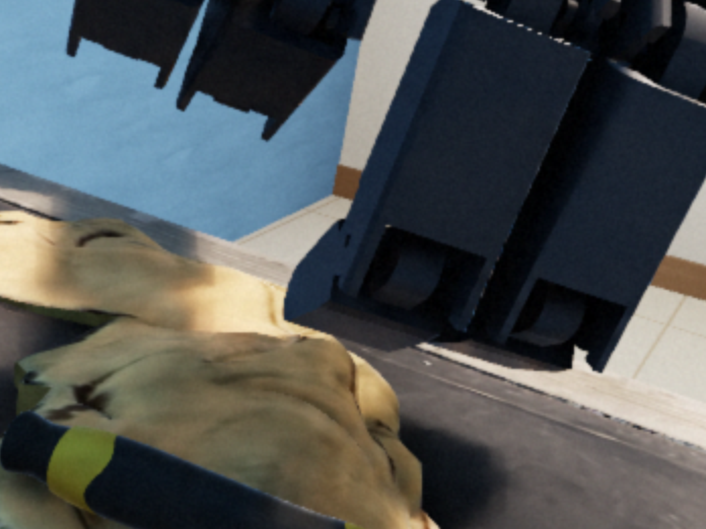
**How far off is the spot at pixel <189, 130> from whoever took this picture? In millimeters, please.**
2187mm

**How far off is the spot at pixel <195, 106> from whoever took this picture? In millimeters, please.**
2179mm

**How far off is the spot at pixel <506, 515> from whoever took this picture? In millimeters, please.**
292mm

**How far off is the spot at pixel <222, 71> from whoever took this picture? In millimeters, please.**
212mm

